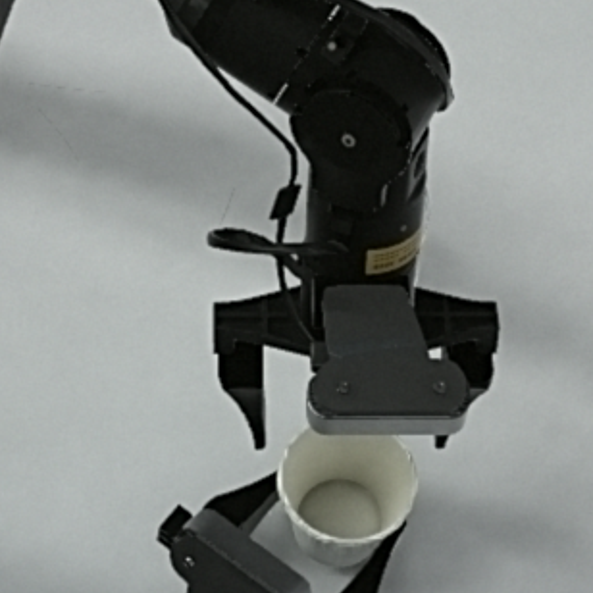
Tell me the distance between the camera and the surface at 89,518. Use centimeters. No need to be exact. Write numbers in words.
One hundred thirty-three centimetres
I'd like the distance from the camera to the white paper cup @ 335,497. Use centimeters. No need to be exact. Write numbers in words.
One hundred thirty-three centimetres
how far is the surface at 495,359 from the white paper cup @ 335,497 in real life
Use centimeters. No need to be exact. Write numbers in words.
Fourteen centimetres
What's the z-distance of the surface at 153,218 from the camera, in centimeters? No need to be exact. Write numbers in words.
One hundred forty-one centimetres
